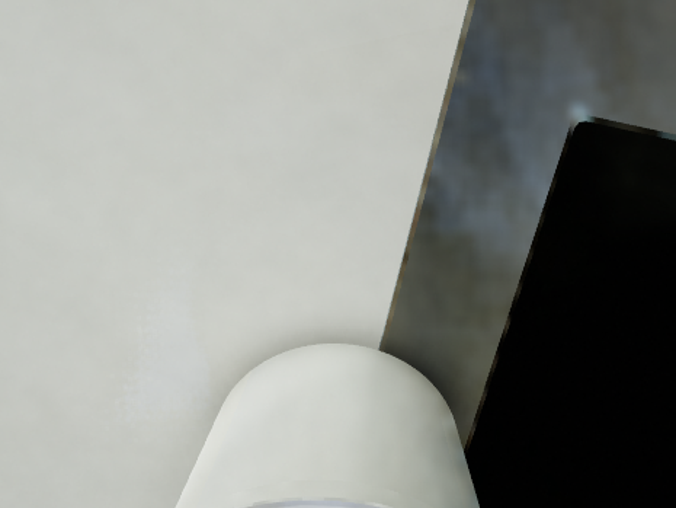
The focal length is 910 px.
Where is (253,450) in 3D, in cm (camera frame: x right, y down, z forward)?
(-1.0, 2.3, 10.5)

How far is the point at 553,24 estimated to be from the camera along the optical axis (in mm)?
113

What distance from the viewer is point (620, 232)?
34.8 centimetres

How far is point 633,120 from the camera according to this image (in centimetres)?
11.9

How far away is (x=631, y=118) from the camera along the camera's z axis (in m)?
0.118

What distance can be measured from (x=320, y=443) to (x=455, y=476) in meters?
0.018

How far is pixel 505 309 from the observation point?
0.425 ft

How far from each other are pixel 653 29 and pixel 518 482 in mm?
271

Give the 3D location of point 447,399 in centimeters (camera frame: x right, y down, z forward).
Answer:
(1.7, 2.2, 13.6)

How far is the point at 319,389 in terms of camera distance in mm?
117

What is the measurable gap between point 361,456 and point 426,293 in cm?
3.3

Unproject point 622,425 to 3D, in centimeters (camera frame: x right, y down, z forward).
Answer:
(10.7, 6.4, 33.0)

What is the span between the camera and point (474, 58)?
115mm

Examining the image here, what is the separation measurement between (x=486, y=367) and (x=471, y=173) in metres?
0.030

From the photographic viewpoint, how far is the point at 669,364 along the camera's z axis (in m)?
0.335

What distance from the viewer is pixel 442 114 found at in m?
0.118
